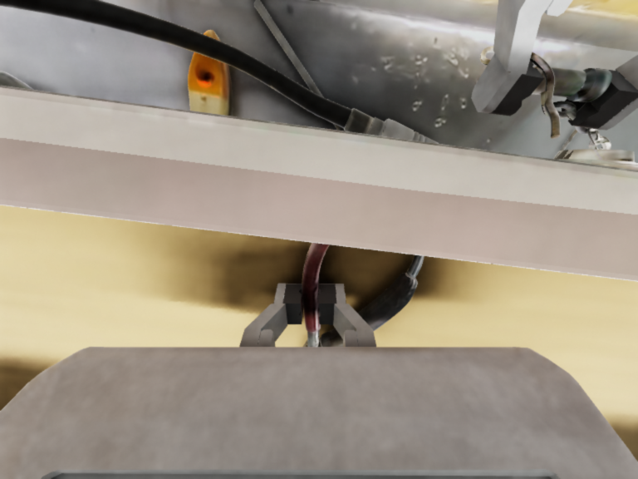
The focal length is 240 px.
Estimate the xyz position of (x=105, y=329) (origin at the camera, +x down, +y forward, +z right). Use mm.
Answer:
(62, 166, -146)

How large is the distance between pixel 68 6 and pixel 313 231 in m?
0.18

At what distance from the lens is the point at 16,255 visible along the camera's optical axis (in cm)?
14.7

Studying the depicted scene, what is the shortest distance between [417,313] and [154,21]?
0.747 feet

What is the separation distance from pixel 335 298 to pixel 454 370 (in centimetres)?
6.1

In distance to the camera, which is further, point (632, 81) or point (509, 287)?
point (509, 287)

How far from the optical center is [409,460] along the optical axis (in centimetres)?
7.0

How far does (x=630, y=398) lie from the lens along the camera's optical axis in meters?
0.18

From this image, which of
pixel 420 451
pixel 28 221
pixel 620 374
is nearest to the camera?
pixel 420 451

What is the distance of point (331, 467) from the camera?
0.07 meters

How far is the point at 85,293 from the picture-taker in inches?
6.14

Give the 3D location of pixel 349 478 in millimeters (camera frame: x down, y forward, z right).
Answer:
(67, 68, 9)

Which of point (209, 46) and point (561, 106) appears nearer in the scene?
point (561, 106)

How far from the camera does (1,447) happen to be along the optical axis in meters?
0.07

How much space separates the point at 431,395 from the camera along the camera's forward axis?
0.274 ft

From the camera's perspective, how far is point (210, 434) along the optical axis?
0.07m

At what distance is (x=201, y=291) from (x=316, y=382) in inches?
4.00

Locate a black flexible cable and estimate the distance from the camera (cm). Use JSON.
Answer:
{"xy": [262, 72], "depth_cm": 16.2}
